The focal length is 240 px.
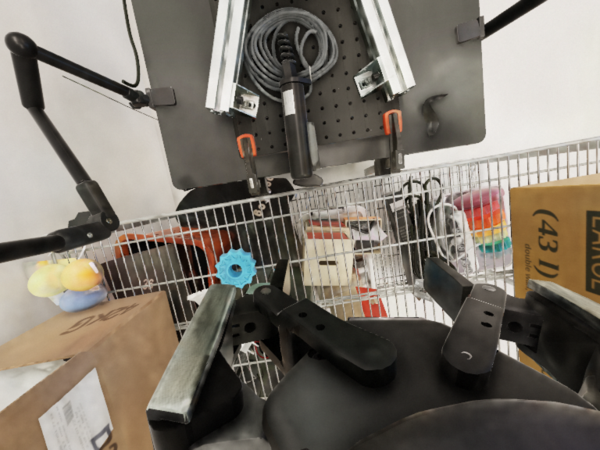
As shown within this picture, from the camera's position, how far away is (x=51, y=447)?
0.275m

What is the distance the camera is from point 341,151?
0.466 metres

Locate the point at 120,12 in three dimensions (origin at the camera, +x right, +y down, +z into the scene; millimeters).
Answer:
(-772, -913, 1053)

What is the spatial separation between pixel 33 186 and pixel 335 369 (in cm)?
84.8

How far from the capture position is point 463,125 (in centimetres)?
45.8

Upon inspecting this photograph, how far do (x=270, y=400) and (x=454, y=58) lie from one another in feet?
1.921

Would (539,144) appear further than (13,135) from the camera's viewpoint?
Yes

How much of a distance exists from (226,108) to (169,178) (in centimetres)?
94.9

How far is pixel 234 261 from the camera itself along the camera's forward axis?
50.1 centimetres

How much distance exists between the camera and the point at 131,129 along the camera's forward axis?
0.991 metres

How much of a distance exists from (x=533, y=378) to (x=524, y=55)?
1620 mm

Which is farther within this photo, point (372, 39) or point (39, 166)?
point (39, 166)

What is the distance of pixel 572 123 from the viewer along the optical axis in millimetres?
1145

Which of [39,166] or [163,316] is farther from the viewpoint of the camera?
[39,166]

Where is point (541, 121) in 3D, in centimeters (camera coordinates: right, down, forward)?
(113.1, -48.4, 114.5)

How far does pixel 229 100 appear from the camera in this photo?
403 millimetres

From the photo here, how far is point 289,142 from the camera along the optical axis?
1.374 feet
